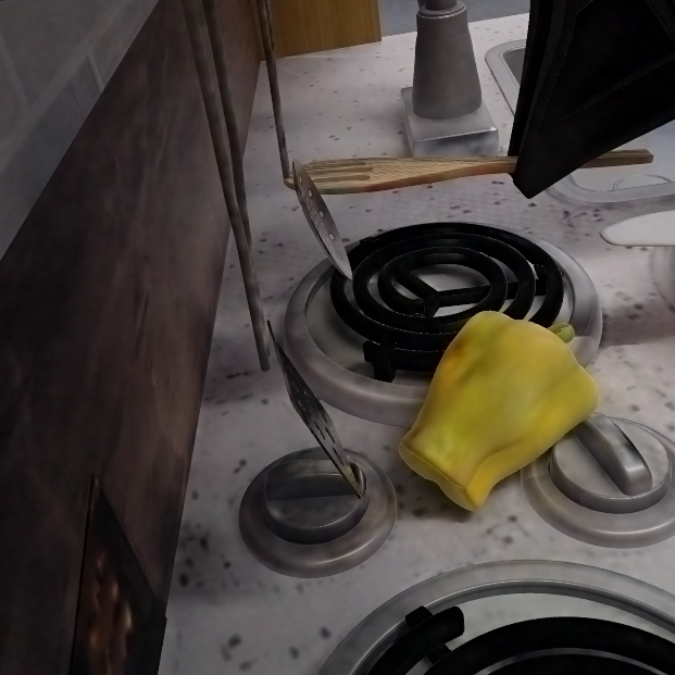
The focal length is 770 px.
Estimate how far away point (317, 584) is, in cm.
24.3
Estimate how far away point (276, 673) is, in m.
0.222
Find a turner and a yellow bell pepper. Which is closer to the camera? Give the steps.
Turner: pixel (244, 246), depth: about 15.7 cm
Yellow bell pepper: pixel (486, 428), depth: about 23.6 cm
Compare the depths: 15.7 < 23.6
Closer: turner
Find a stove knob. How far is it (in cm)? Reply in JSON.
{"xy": [607, 451], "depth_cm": 24.0}
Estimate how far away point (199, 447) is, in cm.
30.1
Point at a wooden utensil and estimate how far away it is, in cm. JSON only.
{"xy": [373, 169], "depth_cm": 32.7}
